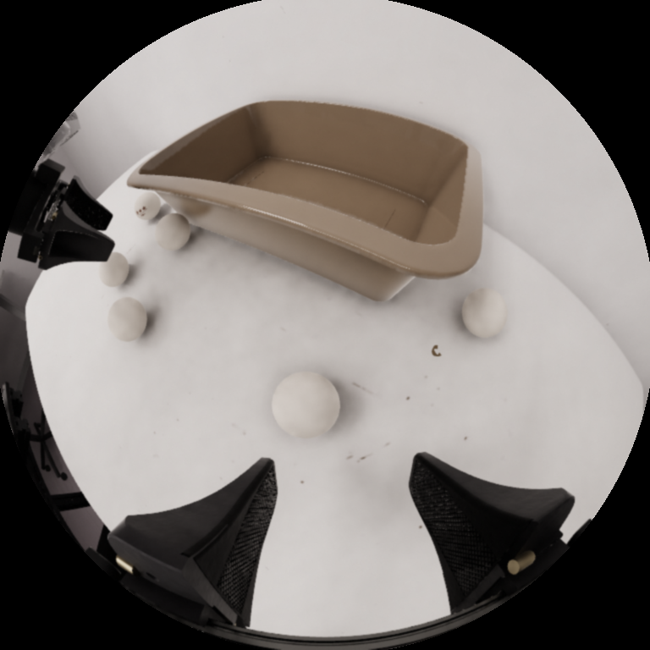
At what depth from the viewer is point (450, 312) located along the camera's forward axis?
0.176 meters

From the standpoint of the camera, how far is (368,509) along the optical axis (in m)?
0.120

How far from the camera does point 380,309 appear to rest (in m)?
0.177

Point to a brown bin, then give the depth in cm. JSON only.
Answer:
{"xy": [371, 165], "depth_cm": 22.5}

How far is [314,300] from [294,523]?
6.74 inches

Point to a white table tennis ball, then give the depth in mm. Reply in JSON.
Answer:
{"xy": [177, 228], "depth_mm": 177}

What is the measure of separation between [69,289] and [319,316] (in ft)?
1.343

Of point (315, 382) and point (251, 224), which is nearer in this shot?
point (315, 382)

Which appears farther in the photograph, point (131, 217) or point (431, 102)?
point (131, 217)

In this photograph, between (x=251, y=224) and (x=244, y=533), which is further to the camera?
(x=251, y=224)

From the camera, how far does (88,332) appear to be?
0.552 feet

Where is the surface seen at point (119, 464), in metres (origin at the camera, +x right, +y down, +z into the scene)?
(-0.189, 0.128, 0.120)

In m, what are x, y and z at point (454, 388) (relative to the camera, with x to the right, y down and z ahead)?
(0.100, 0.049, 0.152)

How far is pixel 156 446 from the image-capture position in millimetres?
132

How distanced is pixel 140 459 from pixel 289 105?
42.0 centimetres

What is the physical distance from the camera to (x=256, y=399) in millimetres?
150

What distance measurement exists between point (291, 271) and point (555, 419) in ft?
1.007

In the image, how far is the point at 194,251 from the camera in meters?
0.203

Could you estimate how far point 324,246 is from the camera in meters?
0.129
